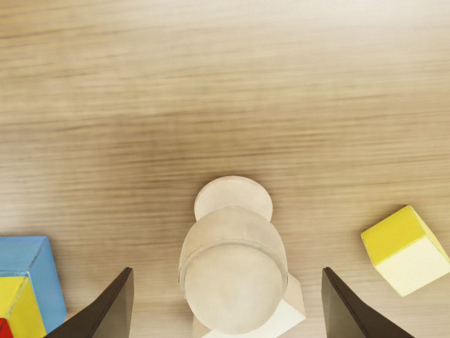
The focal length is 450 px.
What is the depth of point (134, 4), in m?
0.190
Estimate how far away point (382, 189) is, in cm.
23.3
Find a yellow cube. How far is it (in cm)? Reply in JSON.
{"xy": [404, 266], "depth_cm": 22.3}
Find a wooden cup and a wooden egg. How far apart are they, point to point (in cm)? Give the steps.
Wooden cup: at (251, 226), depth ~ 18.9 cm
Wooden egg: at (218, 281), depth ~ 17.2 cm
Offset across the image ~ 2.4 cm
Depth offset = 18.9 - 17.2 = 1.7 cm
Distance = sqrt(offset across the image**2 + depth offset**2) = sqrt(2.4**2 + 1.7**2) = 2.9 cm
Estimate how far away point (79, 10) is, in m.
0.192
